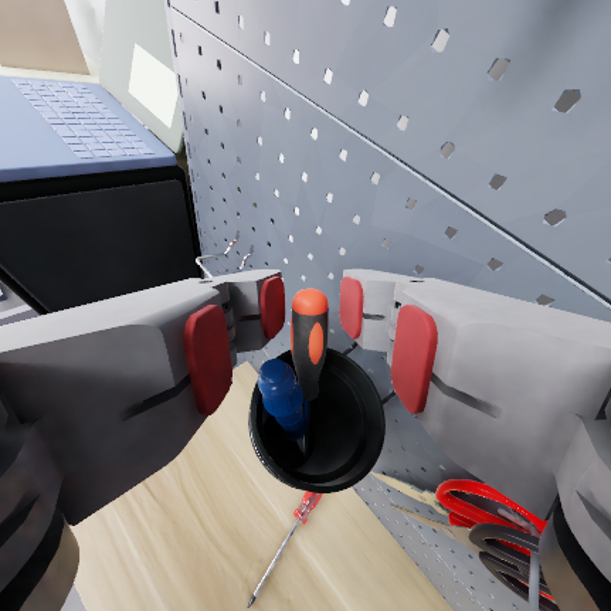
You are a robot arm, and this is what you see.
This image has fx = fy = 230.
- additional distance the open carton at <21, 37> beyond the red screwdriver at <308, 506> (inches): 12.2
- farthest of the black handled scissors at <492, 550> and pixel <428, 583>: pixel <428, 583>
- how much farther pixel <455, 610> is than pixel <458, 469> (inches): 4.0
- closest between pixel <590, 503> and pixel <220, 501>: pixel <590, 503>
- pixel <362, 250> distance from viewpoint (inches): 6.2
